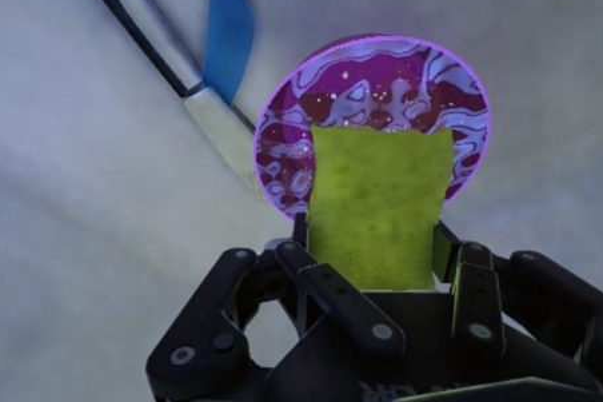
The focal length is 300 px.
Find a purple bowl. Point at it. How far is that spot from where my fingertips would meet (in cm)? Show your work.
Where the fingertips would meet: at (362, 224), depth ~ 17.4 cm
Purple bowl: at (434, 100), depth ~ 13.4 cm
Ahead = object depth - fingertip depth = 13.4 - 17.4 = -4.0 cm
Right of the fingertips ~ 2.7 cm
Down from the fingertips ~ -5.6 cm
Straight-line distance = sqrt(ahead**2 + right**2 + down**2) = sqrt((-4.0)**2 + 2.7**2 + (-5.6)**2) = 7.4 cm
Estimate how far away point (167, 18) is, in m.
0.15
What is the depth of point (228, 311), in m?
0.09
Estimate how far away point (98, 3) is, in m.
0.14
